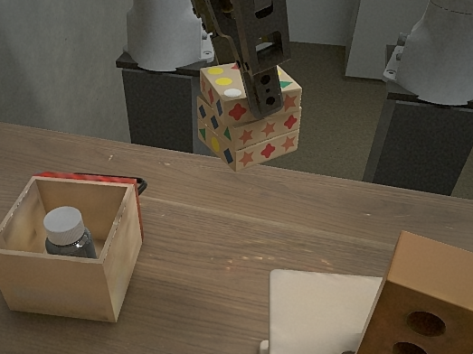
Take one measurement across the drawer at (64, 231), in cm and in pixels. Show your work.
Actual size ~ 14.7 cm
Endpoints: (54, 315), (71, 173)
Size in pixels = sqrt((71 - 54)**2 + (315 - 173)**2) = 143 px
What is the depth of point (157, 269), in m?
0.510
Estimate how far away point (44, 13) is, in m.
1.328
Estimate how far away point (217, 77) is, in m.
0.330
